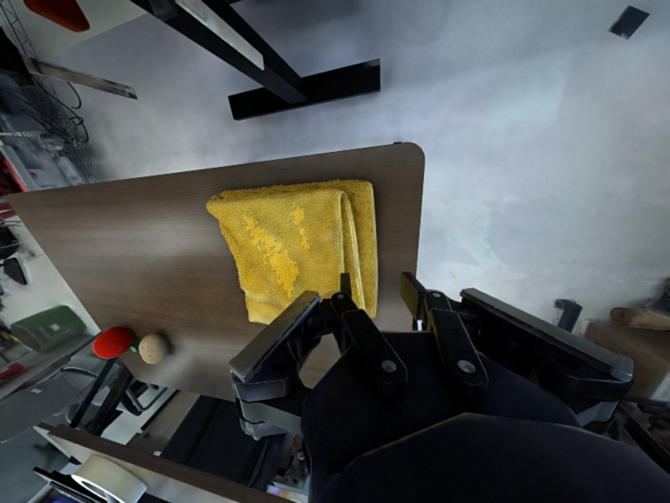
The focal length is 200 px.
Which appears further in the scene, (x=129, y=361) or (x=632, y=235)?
(x=632, y=235)

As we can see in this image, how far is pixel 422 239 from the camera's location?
890mm

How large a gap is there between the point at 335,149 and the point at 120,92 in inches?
24.86

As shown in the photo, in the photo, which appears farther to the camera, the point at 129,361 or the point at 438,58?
the point at 438,58

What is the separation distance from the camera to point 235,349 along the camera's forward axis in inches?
13.49

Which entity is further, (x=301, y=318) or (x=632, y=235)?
(x=632, y=235)

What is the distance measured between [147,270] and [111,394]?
404 millimetres

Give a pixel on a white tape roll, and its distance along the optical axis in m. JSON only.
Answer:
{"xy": [119, 486], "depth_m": 0.308}

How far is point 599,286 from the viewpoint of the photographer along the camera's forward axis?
2.631 feet

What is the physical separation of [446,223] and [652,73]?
2.108ft

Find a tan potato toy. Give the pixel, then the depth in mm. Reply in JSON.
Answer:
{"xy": [149, 352], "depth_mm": 350}

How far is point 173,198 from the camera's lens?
0.245 meters

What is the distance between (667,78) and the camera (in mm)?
555

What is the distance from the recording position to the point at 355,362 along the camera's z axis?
75mm

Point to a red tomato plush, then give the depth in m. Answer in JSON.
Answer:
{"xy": [105, 344], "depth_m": 0.356}

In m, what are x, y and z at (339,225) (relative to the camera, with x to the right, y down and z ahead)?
(0.005, -0.025, 0.187)

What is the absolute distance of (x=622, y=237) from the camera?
2.368 ft

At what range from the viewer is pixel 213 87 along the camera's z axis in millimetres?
839

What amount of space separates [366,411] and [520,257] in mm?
1089

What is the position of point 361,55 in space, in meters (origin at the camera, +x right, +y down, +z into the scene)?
(0.093, -0.687, 0.687)
